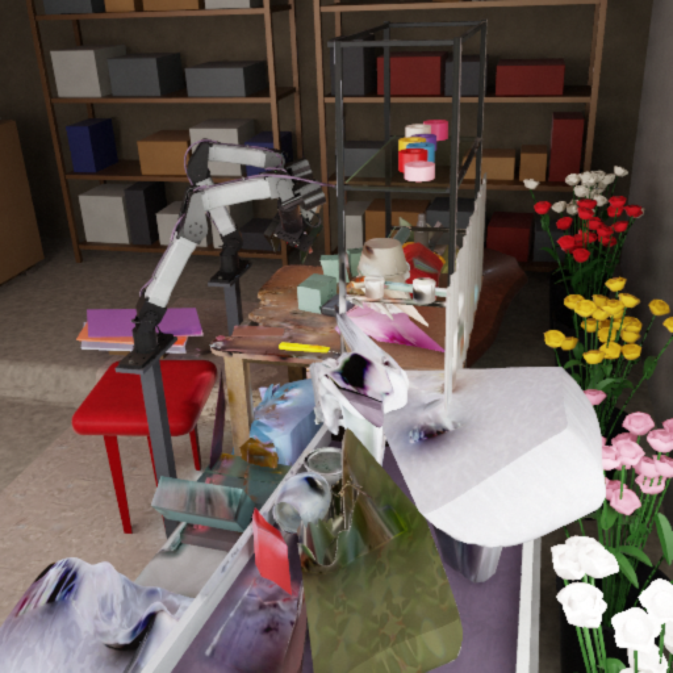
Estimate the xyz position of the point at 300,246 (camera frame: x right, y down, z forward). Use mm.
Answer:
(-100, -249, 2142)

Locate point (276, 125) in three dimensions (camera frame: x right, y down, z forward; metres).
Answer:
(-0.307, -1.082, 3.968)

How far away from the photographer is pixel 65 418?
3.210 metres

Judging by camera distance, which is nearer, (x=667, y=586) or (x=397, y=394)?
(x=667, y=586)

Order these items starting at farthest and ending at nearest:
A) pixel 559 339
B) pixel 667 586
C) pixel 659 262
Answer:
pixel 659 262 > pixel 559 339 > pixel 667 586

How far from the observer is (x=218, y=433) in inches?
85.59

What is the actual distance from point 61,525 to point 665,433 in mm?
1932

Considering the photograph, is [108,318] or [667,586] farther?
[108,318]

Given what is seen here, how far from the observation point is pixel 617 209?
8.931ft

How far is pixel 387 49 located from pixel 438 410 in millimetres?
1167

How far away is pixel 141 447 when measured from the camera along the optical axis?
298.9 cm

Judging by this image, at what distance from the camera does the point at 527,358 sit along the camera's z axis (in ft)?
10.816

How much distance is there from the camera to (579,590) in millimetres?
1090

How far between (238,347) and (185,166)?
28.42 inches

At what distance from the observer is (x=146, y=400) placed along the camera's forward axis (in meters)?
2.150

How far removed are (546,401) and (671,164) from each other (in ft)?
5.889

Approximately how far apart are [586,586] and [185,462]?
6.612 ft

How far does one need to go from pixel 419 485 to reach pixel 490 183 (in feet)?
8.937

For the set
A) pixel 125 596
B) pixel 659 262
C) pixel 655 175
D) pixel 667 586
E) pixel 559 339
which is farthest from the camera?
pixel 655 175

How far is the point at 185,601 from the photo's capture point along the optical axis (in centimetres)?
170.0

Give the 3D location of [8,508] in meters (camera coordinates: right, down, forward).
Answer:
(-1.134, 0.593, 2.675)

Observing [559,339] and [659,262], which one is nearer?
[559,339]

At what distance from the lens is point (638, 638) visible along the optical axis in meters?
1.043
